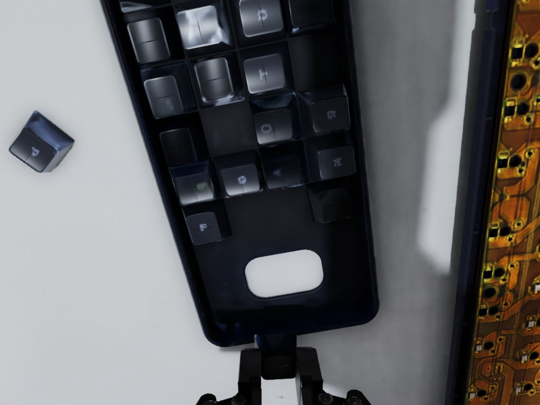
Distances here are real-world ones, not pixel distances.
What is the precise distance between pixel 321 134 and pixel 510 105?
0.07 metres

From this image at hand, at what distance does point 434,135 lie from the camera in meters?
0.17

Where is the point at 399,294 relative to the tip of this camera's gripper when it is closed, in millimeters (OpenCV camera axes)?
(59, -22, 22)

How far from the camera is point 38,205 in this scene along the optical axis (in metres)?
0.17

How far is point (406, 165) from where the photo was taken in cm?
17.2

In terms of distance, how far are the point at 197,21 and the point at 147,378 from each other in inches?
6.83

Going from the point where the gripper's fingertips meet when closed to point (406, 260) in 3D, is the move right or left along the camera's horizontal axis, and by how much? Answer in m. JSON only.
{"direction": "right", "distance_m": 0.060}

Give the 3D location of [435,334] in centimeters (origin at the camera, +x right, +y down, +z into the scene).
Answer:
(8.3, 6.6, 20.7)

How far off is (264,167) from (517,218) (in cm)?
10.0

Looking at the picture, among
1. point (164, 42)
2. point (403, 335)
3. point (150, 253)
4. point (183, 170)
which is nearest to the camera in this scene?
point (164, 42)

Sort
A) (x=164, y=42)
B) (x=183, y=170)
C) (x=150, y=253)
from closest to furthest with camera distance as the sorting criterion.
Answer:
(x=164, y=42) < (x=183, y=170) < (x=150, y=253)

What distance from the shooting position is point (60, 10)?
14.6cm

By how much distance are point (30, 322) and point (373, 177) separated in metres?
0.17

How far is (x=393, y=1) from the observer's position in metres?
0.15

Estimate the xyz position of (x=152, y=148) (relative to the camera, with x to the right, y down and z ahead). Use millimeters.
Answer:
(-45, -21, 159)

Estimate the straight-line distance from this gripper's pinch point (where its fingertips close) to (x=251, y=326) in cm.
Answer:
2.7

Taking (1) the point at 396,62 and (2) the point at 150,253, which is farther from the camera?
(2) the point at 150,253

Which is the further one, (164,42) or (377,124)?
(377,124)

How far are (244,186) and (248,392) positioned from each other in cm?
7.6

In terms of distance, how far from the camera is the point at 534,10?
13.2cm

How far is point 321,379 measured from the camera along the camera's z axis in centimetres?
15.2

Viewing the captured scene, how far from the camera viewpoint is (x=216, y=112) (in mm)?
159

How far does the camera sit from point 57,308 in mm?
194

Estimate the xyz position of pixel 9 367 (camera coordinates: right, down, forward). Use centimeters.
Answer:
(-13.1, 8.3, 20.7)

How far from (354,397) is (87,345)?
0.13m

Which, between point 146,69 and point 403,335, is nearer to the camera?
point 146,69

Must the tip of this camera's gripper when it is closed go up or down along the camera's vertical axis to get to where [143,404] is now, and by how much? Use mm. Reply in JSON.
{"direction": "down", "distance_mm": 41}
